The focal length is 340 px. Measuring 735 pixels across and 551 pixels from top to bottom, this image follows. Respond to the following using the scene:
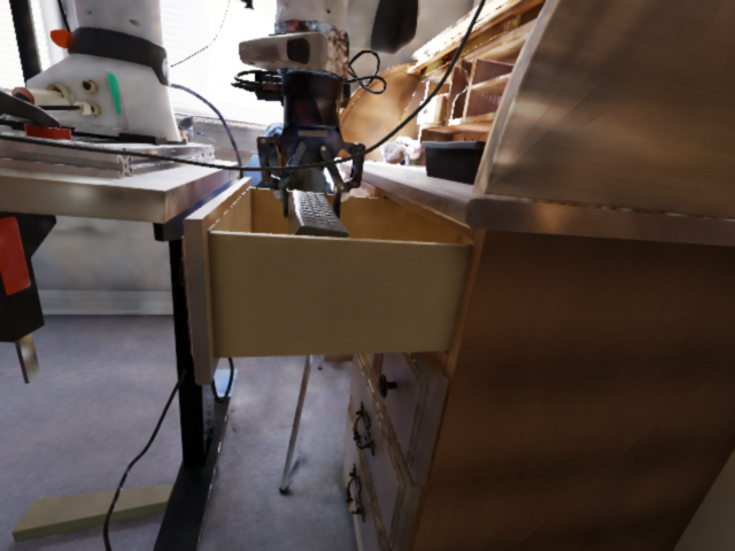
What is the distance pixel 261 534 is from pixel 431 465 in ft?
1.842

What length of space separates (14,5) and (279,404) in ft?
3.817

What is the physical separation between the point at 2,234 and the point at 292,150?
0.990ft

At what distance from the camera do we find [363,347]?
1.097ft

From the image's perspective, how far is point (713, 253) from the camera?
372 millimetres

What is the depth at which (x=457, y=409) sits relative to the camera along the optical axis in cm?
37.2

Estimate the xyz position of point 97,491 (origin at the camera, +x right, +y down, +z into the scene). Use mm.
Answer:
(-624, 499, 776)

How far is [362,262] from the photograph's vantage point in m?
0.302

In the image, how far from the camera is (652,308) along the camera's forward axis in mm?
382

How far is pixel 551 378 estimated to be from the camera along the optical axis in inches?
15.21

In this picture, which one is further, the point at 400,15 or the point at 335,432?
the point at 335,432

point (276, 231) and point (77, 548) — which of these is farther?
point (77, 548)

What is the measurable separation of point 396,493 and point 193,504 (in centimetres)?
51.4

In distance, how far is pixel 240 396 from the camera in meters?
1.115

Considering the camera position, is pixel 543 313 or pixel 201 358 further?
pixel 543 313

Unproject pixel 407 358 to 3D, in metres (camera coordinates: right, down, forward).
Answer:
(0.050, 0.105, 0.423)

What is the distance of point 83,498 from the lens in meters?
0.730
